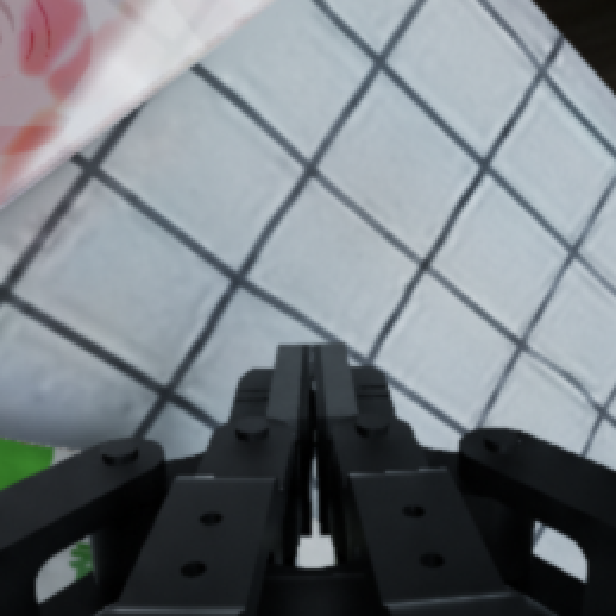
Query: Find how much deeper the spot at pixel <410, 181> is than the spot at pixel <308, 365> in this image. I need it in millimetres. Reply in plain English.
Result: Relative to the spot at pixel <308, 365>, the spot at pixel <410, 181> is further back by 97 mm.
Query: Pick the nearer of the spot at pixel <89, 436> and the spot at pixel <531, 346>. Reply in plain English.
Result: For the spot at pixel <89, 436> versus the spot at pixel <531, 346>, closer to the camera is the spot at pixel <89, 436>.
Query: Could you check which is nearer to the camera, the spot at pixel <151, 331> or the spot at pixel <512, 39>? Reply in plain English.
Result: Of the spot at pixel <512, 39> and the spot at pixel <151, 331>, the one nearer the lens is the spot at pixel <151, 331>.
Query: Give me the range from the camera to the spot at pixel <305, 429>. I need it in millimetres. Reply in plain English.
Result: The distance from the camera to the spot at pixel <305, 429> is 122 mm.
Query: Judging from the image, how far is the spot at pixel <531, 346> from the spot at pixel <151, 331> (millimetres)? Reply in plain English.
Result: The distance of the spot at pixel <531, 346> from the spot at pixel <151, 331> is about 130 mm.
Query: How far is the spot at pixel <89, 436> from the spot at pixel <512, 39> (millimetres)? Reply in plain English.
Result: From the spot at pixel <89, 436> to the spot at pixel <512, 39> it is 178 mm.
